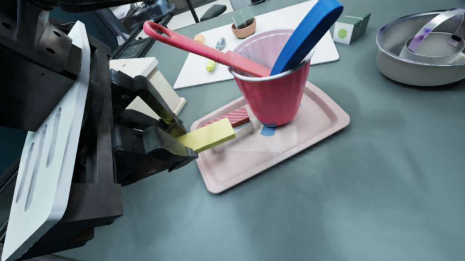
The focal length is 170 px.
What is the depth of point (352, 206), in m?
0.177
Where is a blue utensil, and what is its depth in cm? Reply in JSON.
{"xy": [325, 21], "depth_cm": 12.1}
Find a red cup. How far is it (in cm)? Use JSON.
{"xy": [272, 103], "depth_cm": 19.9}
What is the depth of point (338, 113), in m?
0.230
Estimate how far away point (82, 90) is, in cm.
7.7
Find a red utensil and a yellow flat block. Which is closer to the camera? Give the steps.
Red utensil: pixel (180, 40), depth: about 14.5 cm
Yellow flat block: pixel (201, 142), depth: about 18.3 cm
Compare the depths: 14.5 < 18.3
Closer: red utensil
